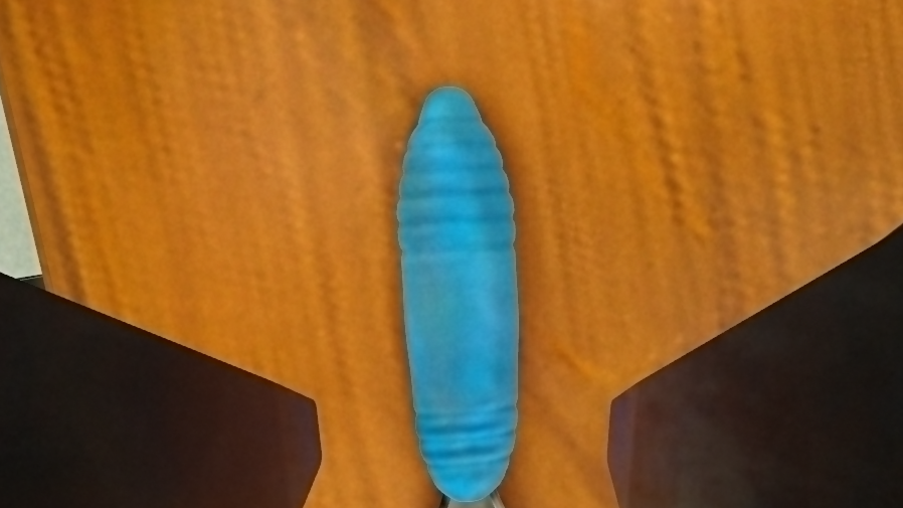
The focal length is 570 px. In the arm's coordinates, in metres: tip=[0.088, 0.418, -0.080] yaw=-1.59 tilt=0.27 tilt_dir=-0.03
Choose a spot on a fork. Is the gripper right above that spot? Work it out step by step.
Fork: at (462, 201)
Spot straight below the gripper: (469, 390)
Error right in the picture ≈ -0.002 m
Error up in the picture ≈ 0.036 m
Picture right, in the arm's axes = (cos(yaw), sin(yaw)) = (cos(-1.59), sin(-1.59)) = (-0.019, -1.000)
Picture up, in the arm's axes = (-sin(yaw), cos(yaw)) = (1.000, -0.019)
Move = error right * picture right + error up * picture up = -0.002 * (-0.019, -1.000) + 0.036 * (1.000, -0.019) = (0.036, 0.001) m
Target = tip + move = (0.088, 0.418) + (0.036, 0.001) = (0.124, 0.419) m
Length of the move = sqrt(0.036^2 + 0.001^2) = 0.036 m
Lined up (within 0.02 m)? 0.036 >= 0.02, so no
